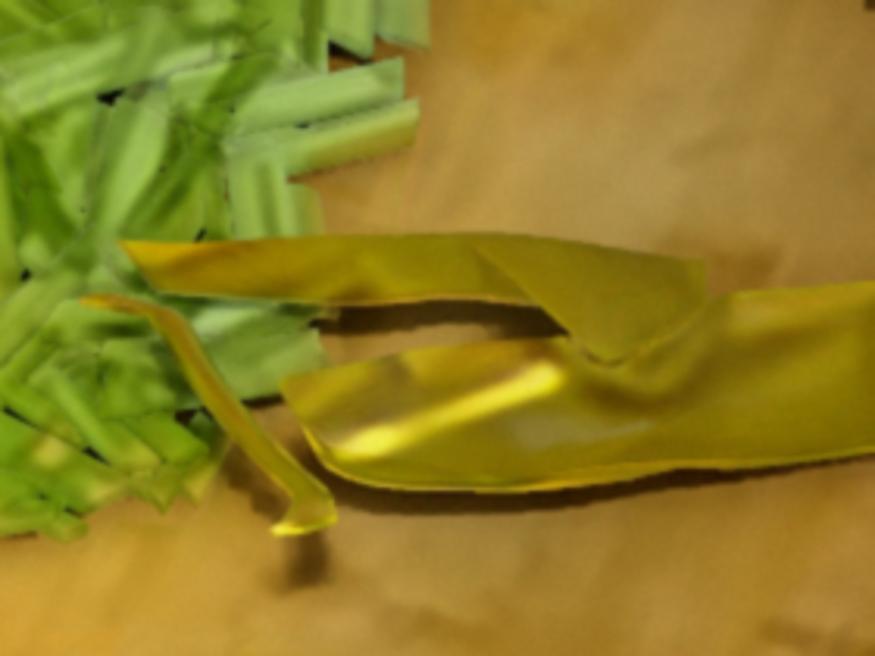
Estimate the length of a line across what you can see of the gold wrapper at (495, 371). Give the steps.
Physical span ≈ 4.8 cm
Endpoints: (495, 231), (495, 490)
Apparent span = 490 − 231 = 259 px
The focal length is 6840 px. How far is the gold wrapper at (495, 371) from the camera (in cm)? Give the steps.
Distance from the camera = focal length × physical span ÷ apparent span = 6840 × 4.8 ÷ 259 = 126.8 cm
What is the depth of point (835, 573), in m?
1.200
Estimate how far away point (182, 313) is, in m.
1.241
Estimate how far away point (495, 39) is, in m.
1.291
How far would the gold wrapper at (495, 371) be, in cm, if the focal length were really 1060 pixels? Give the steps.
Distance from the camera = focal length × physical span ÷ apparent span = 1060 × 4.8 ÷ 259 = 19.6 cm
